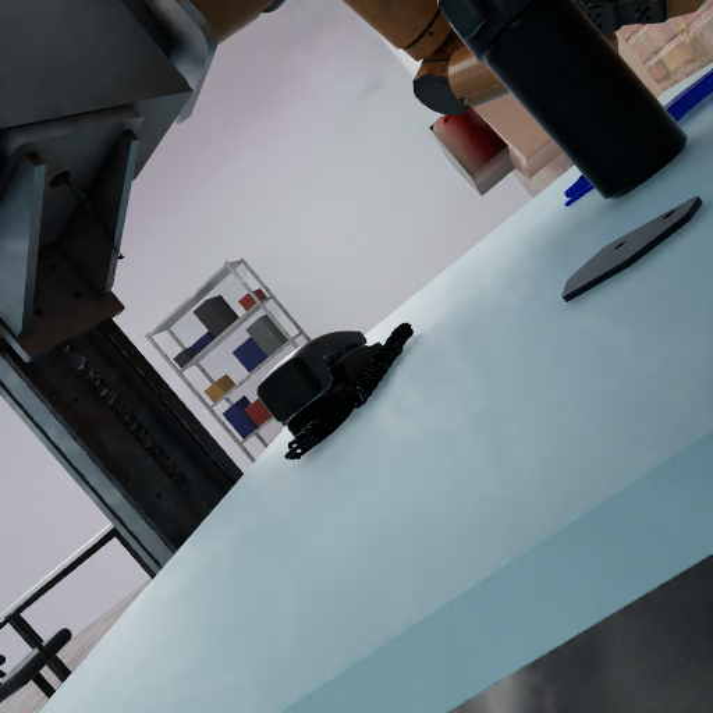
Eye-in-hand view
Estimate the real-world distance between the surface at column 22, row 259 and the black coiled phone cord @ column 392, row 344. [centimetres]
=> 36 centimetres.
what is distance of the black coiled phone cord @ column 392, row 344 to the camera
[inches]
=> 25 inches.
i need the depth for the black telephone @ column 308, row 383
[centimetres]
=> 51 centimetres.
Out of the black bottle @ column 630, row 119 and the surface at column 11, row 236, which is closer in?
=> The black bottle @ column 630, row 119.
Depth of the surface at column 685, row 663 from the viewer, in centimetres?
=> 56 centimetres.
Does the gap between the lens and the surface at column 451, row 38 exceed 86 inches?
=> No.
